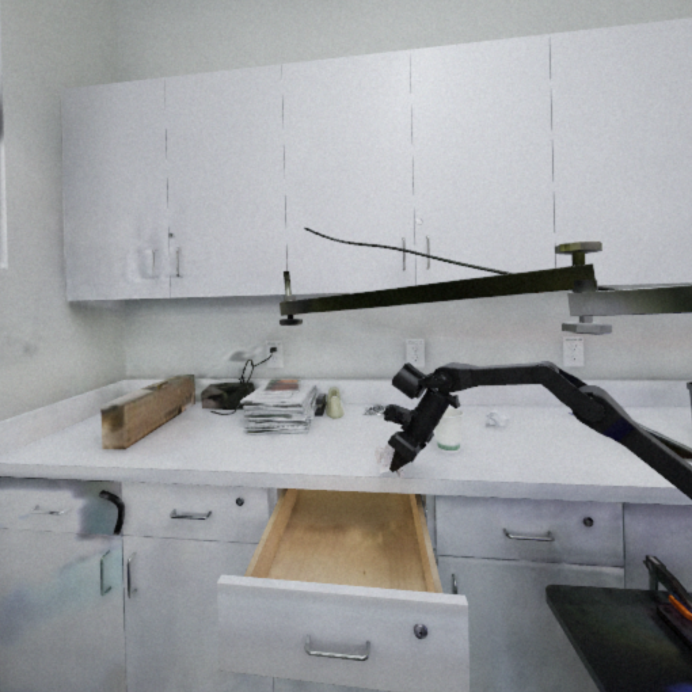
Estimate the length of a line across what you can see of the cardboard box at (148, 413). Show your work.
Physical size: about 15.1 cm
Endpoints: (138, 389), (155, 429)
Size in the image = sqrt((155 - 138)^2 + (429 - 389)^2) = 43 px
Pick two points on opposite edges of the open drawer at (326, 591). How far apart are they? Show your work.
Physical size: about 42.2 cm
Endpoints: (217, 587), (466, 598)
Size in the image = sqrt((466 - 217)^2 + (598 - 587)^2) = 249 px
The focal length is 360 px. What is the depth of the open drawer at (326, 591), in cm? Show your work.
Depth = focal length * physical size / size in the image = 360 * 42.2 / 249 = 61.0 cm
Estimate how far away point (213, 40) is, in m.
1.568
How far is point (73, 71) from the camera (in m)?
1.378
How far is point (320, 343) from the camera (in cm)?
151.4
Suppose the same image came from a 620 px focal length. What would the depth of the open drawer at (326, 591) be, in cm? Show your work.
Depth = focal length * physical size / size in the image = 620 * 42.2 / 249 = 105.1 cm
